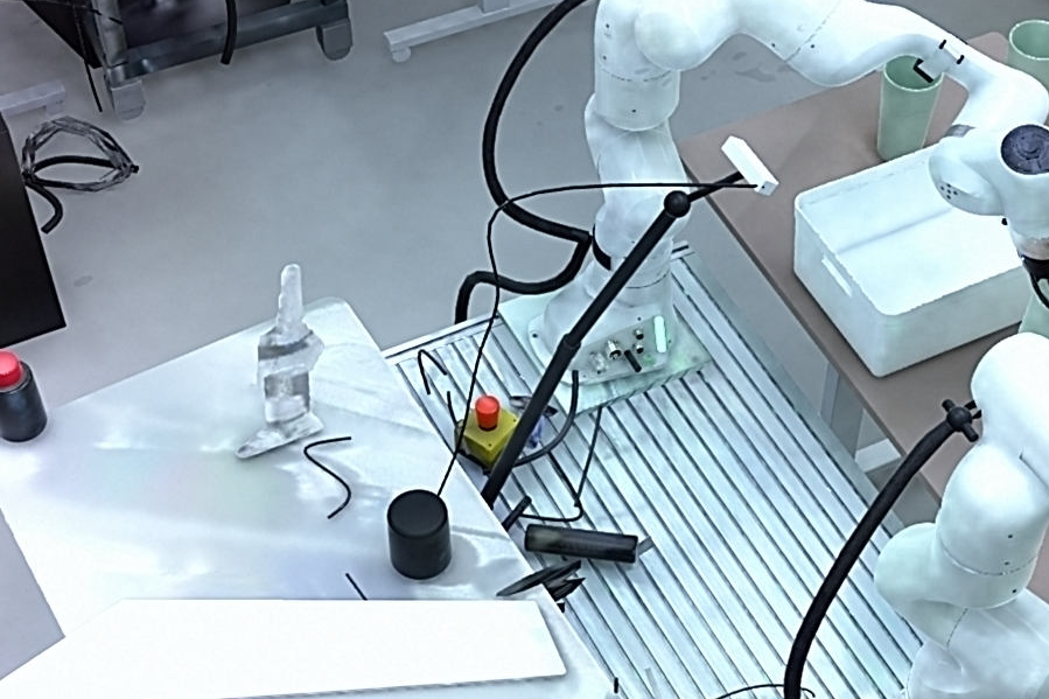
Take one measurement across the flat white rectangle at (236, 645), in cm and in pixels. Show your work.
Actual size ≈ 64.3 cm
Opposite edges: (31, 660), (545, 625)
Size in the image = √((545 − 31)² + (660 − 625)²) = 515 px
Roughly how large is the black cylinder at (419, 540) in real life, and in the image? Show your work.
Actual size ≈ 12.0 cm
Opposite edges: (415, 488), (423, 579)
Size in the image = √((423 − 415)² + (579 − 488)²) = 91 px
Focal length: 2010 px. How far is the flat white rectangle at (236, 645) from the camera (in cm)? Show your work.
Depth = focal length × actual size ÷ size in the image = 2010 × 64.3 ÷ 515 = 251.0 cm
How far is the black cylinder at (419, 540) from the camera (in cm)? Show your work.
Depth = focal length × actual size ÷ size in the image = 2010 × 12.0 ÷ 91 = 265.1 cm
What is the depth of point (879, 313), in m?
2.659
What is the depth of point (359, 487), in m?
2.691
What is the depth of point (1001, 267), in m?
2.898
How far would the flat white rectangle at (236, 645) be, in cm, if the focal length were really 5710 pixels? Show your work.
Depth = focal length × actual size ÷ size in the image = 5710 × 64.3 ÷ 515 = 712.9 cm
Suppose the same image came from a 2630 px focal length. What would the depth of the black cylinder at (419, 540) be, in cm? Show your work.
Depth = focal length × actual size ÷ size in the image = 2630 × 12.0 ÷ 91 = 346.8 cm
